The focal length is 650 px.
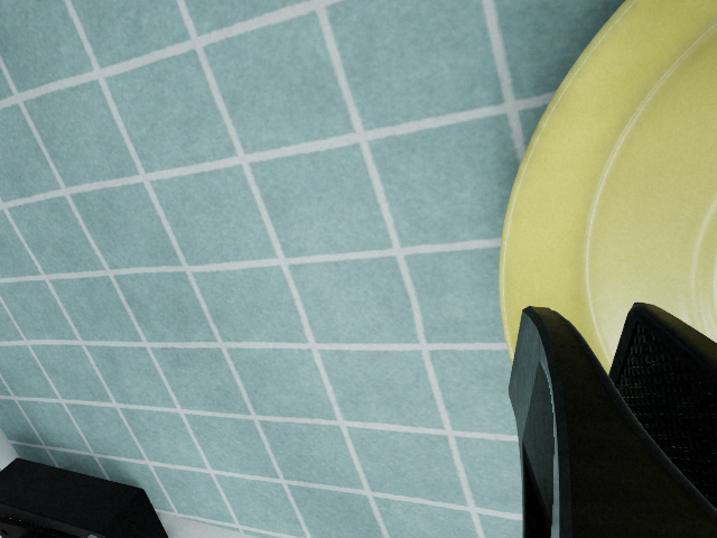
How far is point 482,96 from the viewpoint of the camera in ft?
0.58

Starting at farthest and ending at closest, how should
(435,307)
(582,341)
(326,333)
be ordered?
(326,333)
(435,307)
(582,341)

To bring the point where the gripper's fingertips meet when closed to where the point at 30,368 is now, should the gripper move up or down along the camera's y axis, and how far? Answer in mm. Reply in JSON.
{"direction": "down", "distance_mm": 43}

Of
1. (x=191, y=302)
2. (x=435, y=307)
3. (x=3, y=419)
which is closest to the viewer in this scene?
(x=435, y=307)

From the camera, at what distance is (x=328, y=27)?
0.19 metres

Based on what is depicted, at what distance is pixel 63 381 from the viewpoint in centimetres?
35.8

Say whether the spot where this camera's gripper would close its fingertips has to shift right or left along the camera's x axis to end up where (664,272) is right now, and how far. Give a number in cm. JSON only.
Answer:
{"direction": "right", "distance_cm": 3.5}

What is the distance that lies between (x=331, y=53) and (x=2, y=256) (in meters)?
0.22

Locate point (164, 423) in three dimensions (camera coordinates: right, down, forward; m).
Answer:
(-0.100, 0.079, 0.333)

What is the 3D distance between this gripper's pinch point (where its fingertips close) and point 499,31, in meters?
0.09

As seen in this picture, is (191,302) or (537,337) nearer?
(537,337)

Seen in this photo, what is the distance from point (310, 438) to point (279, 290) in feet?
0.25

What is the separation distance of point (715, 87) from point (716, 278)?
0.150 feet

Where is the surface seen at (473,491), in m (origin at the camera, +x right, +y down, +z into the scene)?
(0.045, 0.088, 0.255)

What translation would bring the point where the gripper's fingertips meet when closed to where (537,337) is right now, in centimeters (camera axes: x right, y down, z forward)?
(-1.1, -0.3, -1.4)

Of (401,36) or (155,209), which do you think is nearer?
(401,36)

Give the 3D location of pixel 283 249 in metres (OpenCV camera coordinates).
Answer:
(-0.027, -0.007, 0.236)

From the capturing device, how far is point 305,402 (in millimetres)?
274

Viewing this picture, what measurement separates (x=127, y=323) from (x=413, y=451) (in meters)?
0.15

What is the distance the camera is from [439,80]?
0.588 ft

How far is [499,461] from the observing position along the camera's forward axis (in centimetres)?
24.0

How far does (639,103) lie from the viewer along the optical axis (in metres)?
0.14

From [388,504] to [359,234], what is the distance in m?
0.13

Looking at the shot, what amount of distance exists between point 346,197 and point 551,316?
11.6cm

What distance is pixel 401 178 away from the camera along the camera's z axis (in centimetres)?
20.0

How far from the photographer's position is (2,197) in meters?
0.30

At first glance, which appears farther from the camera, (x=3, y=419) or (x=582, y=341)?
(x=3, y=419)
